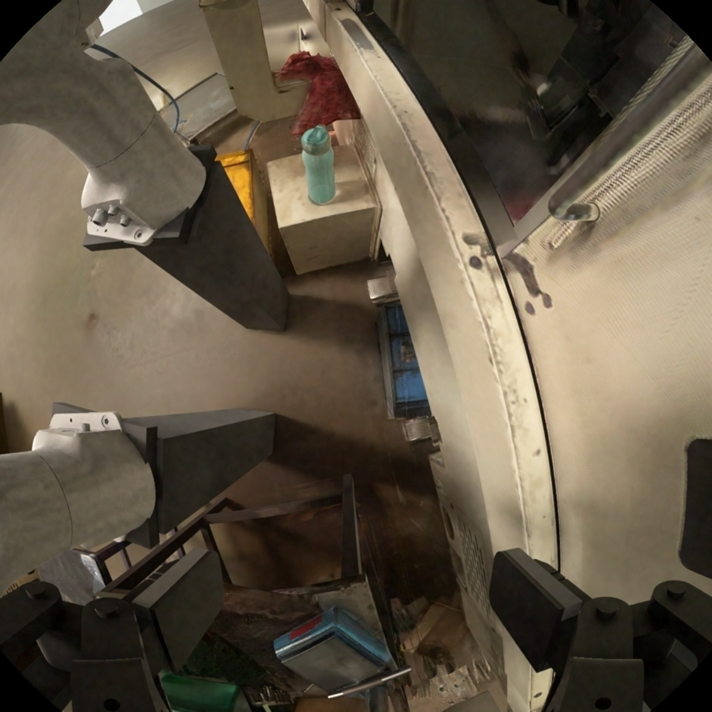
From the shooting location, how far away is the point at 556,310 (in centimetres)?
18.8

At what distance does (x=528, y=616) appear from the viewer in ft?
0.17

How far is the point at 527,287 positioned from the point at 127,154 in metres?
0.42

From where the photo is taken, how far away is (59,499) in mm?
177

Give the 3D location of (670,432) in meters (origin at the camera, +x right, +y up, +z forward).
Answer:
(0.161, -0.039, 0.102)

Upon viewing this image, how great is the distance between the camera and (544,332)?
0.683ft

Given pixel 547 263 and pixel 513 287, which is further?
pixel 513 287

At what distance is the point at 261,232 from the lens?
0.97 m

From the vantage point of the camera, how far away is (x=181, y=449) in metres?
0.40

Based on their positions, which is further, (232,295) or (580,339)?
(232,295)

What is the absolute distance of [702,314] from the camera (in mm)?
77

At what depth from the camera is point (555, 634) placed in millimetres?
41

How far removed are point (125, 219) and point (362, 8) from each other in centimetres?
49.9

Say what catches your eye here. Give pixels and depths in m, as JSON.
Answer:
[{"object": "teal water bottle", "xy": [322, 183], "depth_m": 0.692}, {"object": "blue dial gauge stand", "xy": [334, 664], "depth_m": 0.277}, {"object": "thin metal rod", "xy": [392, 675], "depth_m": 0.268}]

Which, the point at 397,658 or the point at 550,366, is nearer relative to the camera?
the point at 550,366

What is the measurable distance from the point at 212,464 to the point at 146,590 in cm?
53.6

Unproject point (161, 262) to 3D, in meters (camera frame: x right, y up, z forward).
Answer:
(-0.351, 0.168, 0.483)
